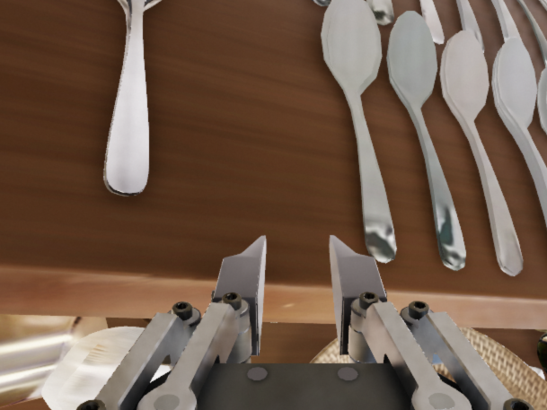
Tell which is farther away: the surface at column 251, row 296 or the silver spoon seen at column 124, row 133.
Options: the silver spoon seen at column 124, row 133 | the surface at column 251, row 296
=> the silver spoon seen at column 124, row 133
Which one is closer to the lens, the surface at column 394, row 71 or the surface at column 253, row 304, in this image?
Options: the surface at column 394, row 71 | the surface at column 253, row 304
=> the surface at column 253, row 304
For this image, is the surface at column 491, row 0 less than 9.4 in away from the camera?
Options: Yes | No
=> No
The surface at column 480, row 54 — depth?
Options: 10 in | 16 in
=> 16 in
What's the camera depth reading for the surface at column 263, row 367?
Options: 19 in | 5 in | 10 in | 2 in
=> 5 in
